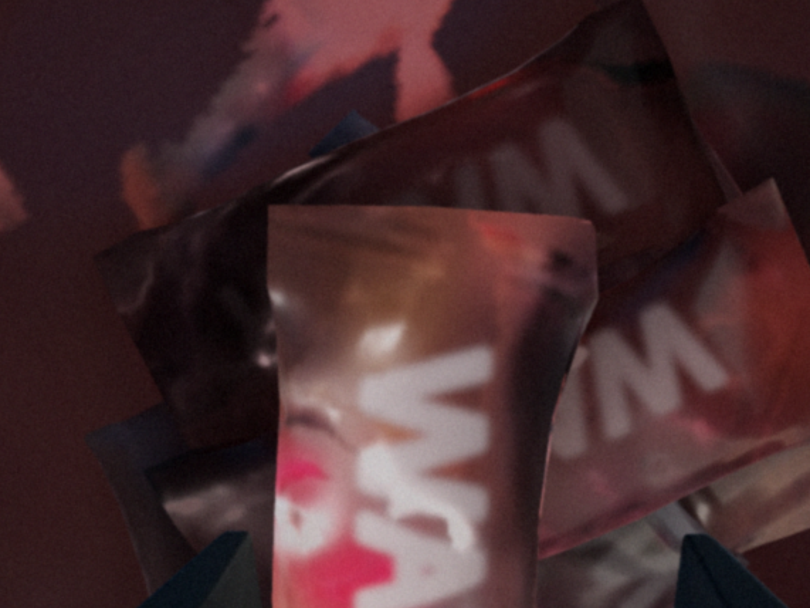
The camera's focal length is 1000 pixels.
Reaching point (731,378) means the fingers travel 1.3 inches right, 0.6 inches up and 0.8 inches forward.
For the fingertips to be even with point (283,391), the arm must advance 0.4 inches.
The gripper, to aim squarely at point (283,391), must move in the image up.
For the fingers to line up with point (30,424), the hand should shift 2.5 inches left.
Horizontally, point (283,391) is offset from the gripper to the left.
